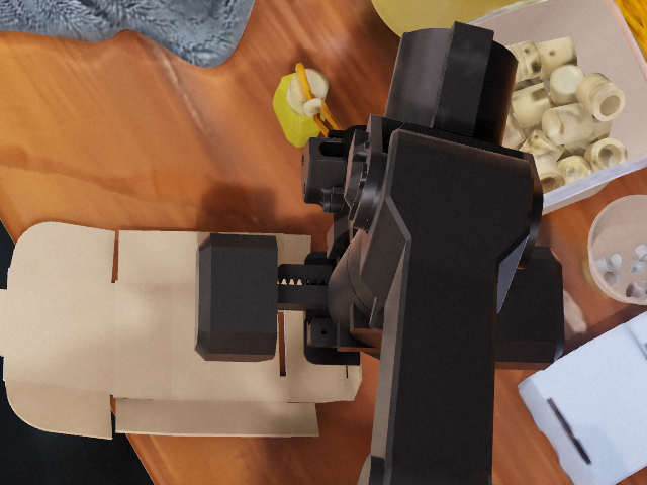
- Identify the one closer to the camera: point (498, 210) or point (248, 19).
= point (498, 210)
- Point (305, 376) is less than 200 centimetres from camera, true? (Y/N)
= Y
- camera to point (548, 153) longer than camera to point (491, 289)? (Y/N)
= Y
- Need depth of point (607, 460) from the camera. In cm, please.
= 106.3
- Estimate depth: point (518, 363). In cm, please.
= 98.9
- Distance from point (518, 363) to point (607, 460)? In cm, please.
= 11.0
